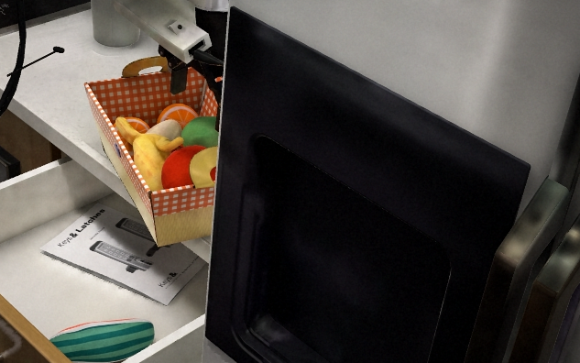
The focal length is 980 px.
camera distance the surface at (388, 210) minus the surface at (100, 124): -0.54 metres
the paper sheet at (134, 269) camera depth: 1.38 metres
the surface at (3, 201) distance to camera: 1.37 metres
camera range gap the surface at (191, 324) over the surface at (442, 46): 0.54 metres
